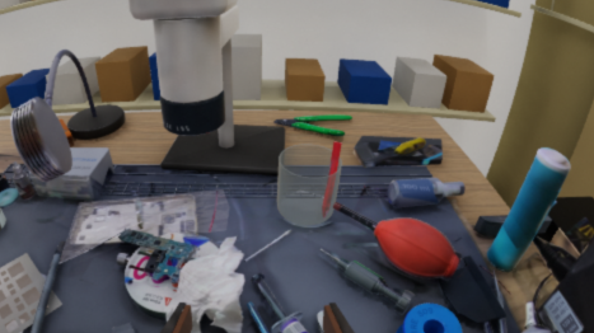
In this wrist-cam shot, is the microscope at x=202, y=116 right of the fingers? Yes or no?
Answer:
no
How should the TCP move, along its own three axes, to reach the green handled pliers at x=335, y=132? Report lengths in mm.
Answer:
You'd move 131mm to the right, 126mm up and 397mm forward.
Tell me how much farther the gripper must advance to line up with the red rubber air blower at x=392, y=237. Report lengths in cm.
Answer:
Looks like 14.1cm.
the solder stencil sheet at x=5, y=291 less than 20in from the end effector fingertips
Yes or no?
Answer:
yes
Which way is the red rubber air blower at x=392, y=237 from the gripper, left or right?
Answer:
That's right.
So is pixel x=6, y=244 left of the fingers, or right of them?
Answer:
Hmm, left.
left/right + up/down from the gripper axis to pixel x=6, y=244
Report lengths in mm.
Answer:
The alignment correction needed for pixel x=6, y=244 in the gripper's frame is 322mm to the left and 23mm down.
